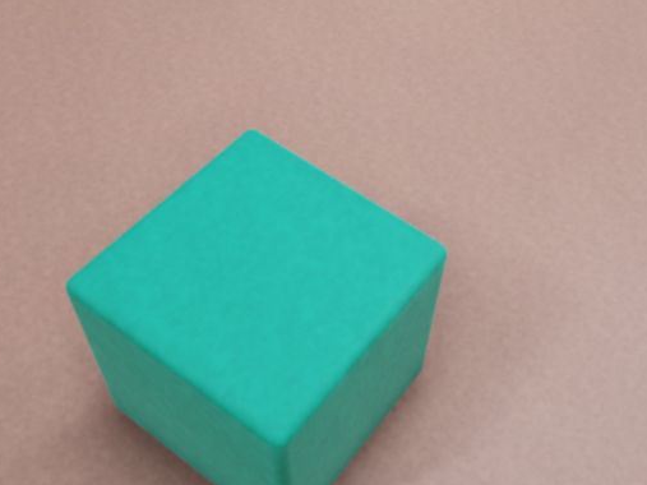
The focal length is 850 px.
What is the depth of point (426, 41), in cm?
27.1
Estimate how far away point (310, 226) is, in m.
0.16
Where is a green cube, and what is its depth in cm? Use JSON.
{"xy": [239, 319], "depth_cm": 14.6}
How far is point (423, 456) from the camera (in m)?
0.19
